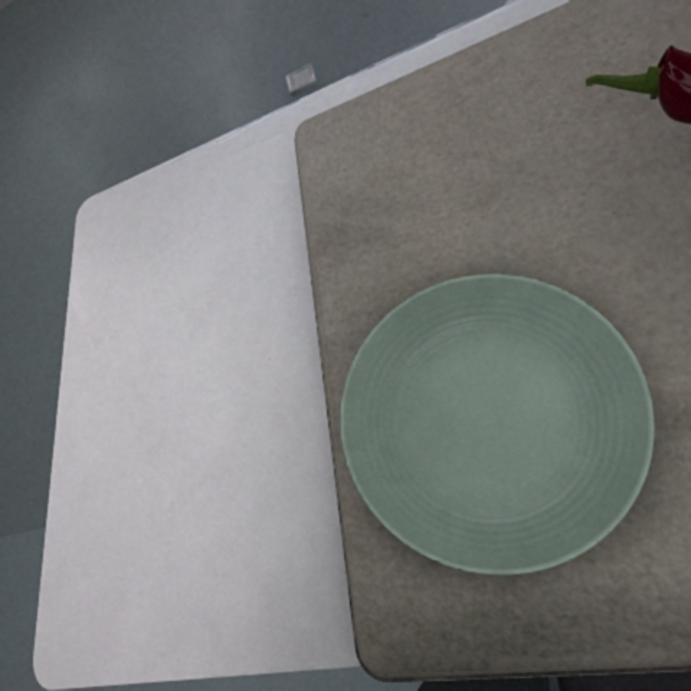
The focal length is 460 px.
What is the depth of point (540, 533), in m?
0.28
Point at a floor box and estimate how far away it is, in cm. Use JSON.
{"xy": [308, 79], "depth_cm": 165.3}
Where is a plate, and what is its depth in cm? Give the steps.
Location: (539, 441)
Edges: (387, 314), (607, 534)
Size in the image = √((607 − 387)² + (534 − 314)²) = 311 px
Physical size ≈ 19.5 cm
Depth = focal length × physical size ÷ size in the image = 460 × 19.5 ÷ 311 = 28.8 cm
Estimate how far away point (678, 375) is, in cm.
29.5
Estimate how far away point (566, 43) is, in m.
0.40
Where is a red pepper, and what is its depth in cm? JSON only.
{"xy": [681, 78], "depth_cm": 26.0}
